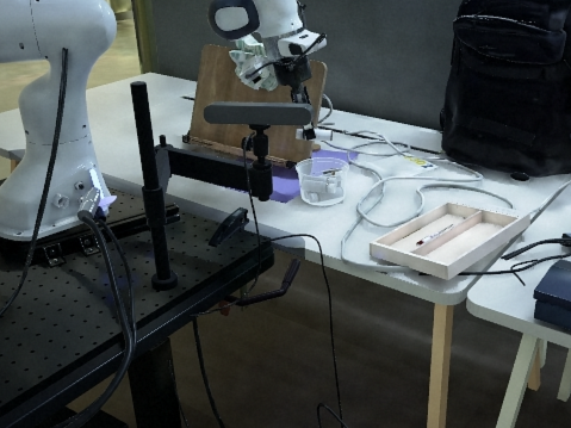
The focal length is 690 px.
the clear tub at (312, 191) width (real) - 0.10 m.
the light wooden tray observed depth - 1.38 m.
